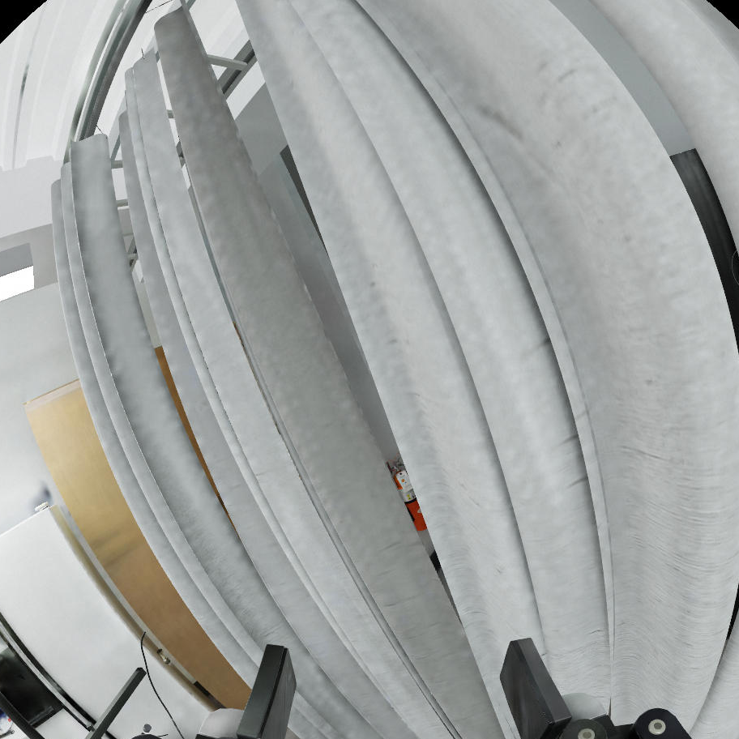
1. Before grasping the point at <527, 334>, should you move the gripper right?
Yes
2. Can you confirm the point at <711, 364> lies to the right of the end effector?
Yes
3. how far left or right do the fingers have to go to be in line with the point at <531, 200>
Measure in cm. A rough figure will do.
10 cm to the right, approximately.
